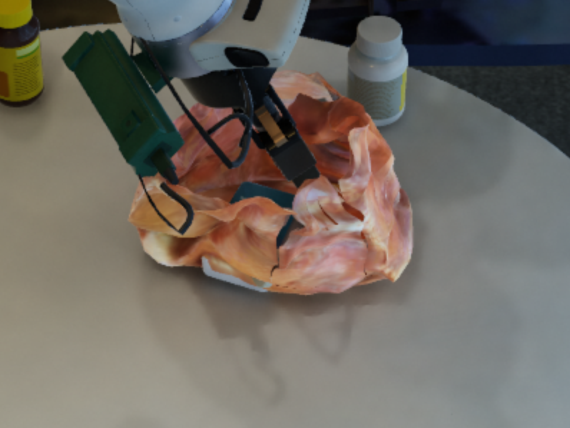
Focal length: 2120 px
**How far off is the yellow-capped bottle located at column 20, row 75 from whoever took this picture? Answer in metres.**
1.92 meters.

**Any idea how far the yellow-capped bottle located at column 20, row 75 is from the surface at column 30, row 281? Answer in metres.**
0.23 meters.

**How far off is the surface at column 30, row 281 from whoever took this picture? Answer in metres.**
1.80 meters.

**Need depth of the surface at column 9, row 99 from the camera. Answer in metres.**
1.94 meters.

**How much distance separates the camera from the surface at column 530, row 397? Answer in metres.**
1.71 meters.

